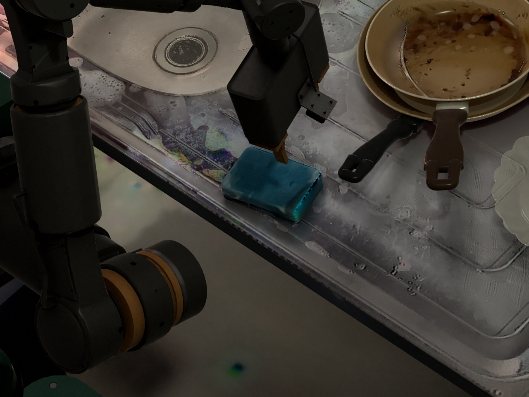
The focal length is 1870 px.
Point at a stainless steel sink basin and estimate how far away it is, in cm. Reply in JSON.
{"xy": [175, 94], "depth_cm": 239.8}
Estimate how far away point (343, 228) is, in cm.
221.5
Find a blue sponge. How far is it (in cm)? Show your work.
Location: (288, 187)
Endpoints: (230, 169), (314, 199)
Apparent size = √((314 − 230)² + (199 − 169)²) = 89 px
Real size ≈ 11.1 cm
Distance = focal length × real size / apparent size = 1870 × 11.1 / 89 = 233.2 cm
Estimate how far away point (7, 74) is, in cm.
246.2
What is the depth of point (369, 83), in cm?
231.7
